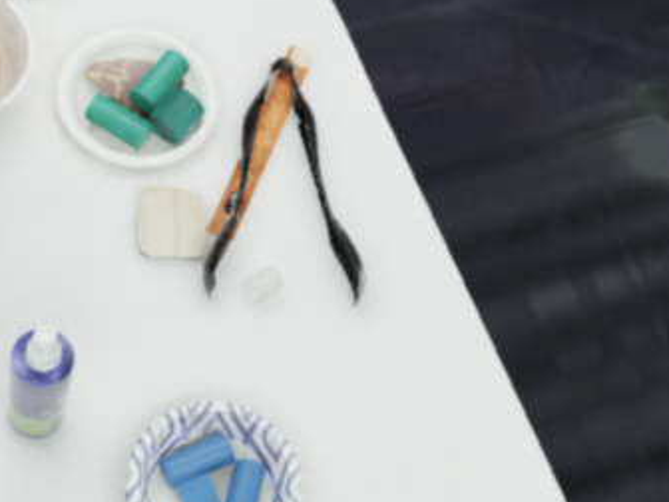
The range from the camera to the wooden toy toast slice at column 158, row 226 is one hundred sixty-nine centimetres.
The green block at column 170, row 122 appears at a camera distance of one hundred seventy centimetres.
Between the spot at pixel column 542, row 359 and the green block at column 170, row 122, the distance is one hundred centimetres.
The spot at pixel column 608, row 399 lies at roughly two hundred fifty-five centimetres from the camera.
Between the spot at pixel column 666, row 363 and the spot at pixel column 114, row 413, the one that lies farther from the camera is the spot at pixel column 666, row 363.
